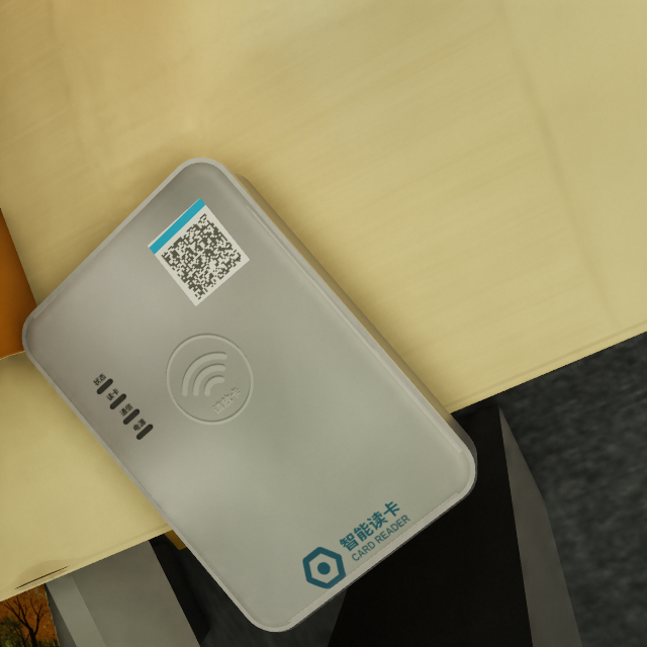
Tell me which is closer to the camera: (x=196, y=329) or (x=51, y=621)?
(x=196, y=329)

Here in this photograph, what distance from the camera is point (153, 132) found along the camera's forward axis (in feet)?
0.780

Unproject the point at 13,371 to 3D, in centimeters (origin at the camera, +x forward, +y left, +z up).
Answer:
(25.8, 10.6, -1.6)

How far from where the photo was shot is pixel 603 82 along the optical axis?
211mm

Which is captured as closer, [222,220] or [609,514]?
[222,220]

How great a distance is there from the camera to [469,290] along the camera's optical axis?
0.225m

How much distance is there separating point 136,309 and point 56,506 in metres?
0.086

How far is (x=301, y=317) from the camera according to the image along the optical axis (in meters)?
0.214

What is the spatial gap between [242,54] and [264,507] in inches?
5.39

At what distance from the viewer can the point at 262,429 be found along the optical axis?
0.220 metres

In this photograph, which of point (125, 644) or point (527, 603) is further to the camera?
point (527, 603)

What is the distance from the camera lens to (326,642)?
1.043m

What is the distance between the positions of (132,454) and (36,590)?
0.575 ft

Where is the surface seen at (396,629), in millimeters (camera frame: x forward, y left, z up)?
(487, -47, -197)

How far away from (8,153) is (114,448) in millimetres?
104

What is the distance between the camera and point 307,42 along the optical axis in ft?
0.739

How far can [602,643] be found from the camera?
0.971 metres
